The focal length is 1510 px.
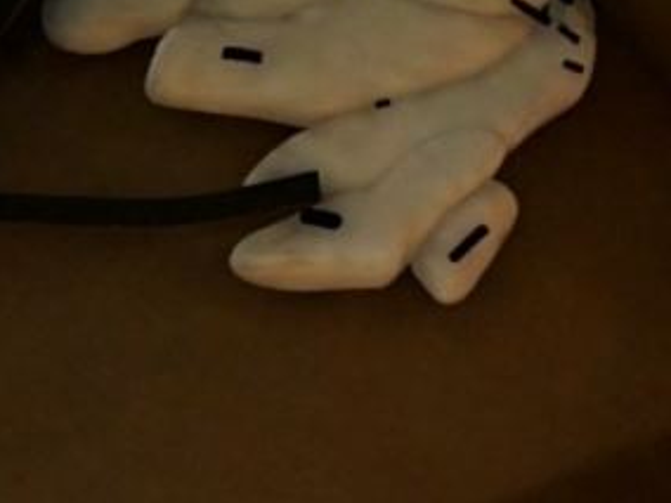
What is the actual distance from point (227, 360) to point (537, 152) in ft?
0.643

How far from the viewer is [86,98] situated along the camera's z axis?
0.806 m

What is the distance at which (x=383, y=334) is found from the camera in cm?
71.7

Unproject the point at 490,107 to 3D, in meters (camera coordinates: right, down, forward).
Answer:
(0.075, -0.070, 0.730)

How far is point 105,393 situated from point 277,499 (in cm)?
9.8

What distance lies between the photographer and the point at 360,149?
0.715 m

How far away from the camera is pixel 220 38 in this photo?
0.746 meters

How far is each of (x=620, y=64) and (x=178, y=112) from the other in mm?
237

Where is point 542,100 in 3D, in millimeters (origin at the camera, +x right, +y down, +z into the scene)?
(101, -74, 738)

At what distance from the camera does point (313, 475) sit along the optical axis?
2.224 ft

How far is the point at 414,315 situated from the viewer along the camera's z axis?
72.3cm

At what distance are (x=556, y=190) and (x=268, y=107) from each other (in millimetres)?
151

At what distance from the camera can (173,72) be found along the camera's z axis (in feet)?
2.419

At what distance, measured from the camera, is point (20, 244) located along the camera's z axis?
0.753 metres

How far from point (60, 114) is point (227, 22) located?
110 millimetres

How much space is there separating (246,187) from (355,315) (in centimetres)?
8.1

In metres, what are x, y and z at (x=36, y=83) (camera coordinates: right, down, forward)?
(-0.159, -0.089, 0.814)

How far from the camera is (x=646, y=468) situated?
67.7 cm
